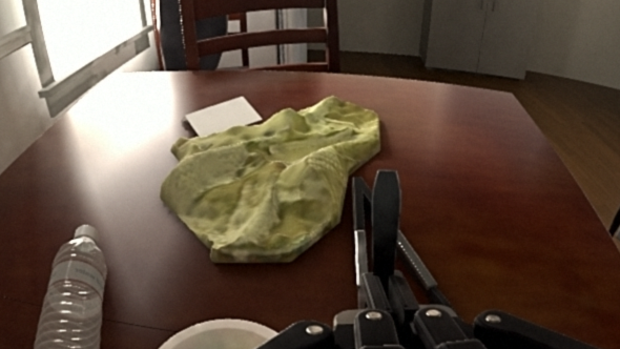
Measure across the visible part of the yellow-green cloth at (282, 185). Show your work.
Actual span ≈ 27.0 cm
Edges: (175, 215), (362, 164)
Span in the image = √((362 - 175)² + (215 - 164)²) = 194 px
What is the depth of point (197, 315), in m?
0.386
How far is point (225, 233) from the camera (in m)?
0.469
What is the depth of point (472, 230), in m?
0.492
